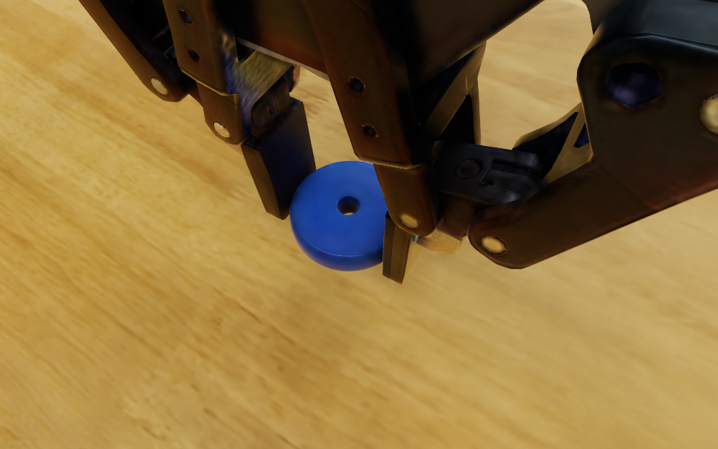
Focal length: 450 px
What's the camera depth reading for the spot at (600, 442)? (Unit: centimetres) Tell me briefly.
Roughly 14.6cm.
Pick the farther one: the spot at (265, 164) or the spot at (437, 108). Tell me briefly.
Probably the spot at (265, 164).
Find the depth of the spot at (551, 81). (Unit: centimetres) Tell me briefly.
22.3cm.
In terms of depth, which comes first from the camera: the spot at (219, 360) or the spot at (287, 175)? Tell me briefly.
The spot at (287, 175) is the nearer one.
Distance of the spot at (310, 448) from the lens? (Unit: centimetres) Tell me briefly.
Looks like 15.0cm.
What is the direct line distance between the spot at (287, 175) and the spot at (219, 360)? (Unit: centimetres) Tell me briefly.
Somewhere around 7.6cm.
